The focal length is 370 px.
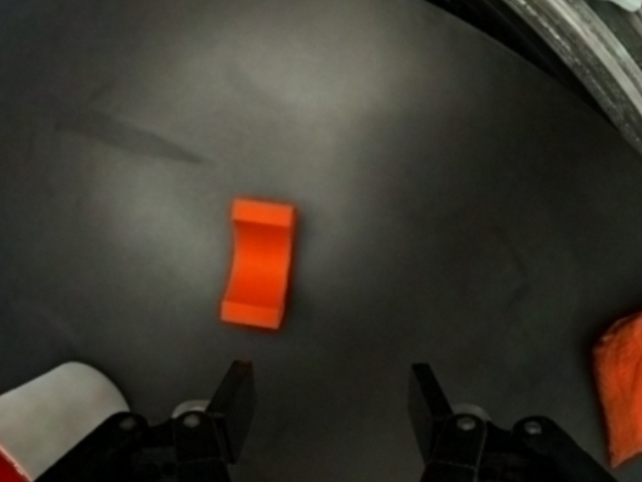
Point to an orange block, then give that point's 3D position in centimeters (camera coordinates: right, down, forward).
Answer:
(253, 222), at (-3.2, -0.9, 17.4)

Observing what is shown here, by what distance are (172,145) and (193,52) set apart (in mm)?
60

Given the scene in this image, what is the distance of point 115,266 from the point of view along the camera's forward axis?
0.205m

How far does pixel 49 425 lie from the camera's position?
13.5 centimetres

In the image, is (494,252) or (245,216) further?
(494,252)

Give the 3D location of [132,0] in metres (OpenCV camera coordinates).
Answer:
(-0.132, -0.164, 0.192)

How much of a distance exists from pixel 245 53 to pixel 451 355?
0.729ft

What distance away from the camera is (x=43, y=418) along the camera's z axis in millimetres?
136

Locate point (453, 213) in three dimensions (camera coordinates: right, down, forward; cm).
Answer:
(7.7, -1.6, 20.5)

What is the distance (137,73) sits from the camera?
0.645 feet

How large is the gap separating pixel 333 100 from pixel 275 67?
0.132 feet

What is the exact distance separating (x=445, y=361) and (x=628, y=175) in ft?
0.645

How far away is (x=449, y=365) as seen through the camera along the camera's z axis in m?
0.211

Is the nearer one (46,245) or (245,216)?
(245,216)

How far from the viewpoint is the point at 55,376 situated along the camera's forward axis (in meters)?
0.176

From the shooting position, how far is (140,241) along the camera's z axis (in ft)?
0.669

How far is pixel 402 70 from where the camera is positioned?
19.8 cm
